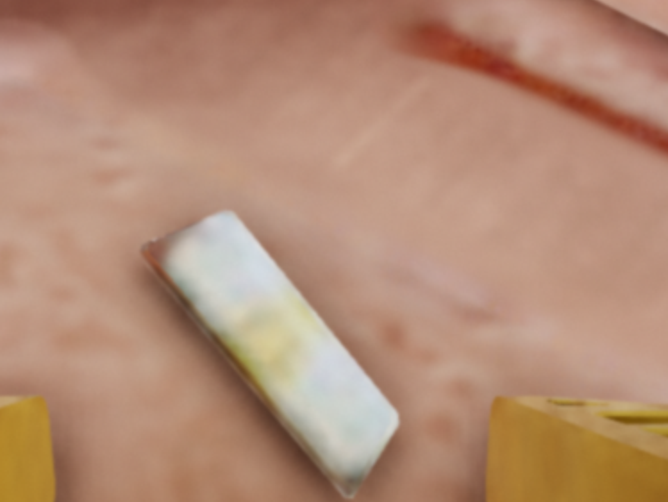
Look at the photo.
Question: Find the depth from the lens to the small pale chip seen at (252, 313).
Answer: ~111 mm.

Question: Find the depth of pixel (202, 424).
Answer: ~110 mm.

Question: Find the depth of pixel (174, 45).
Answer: ~135 mm.

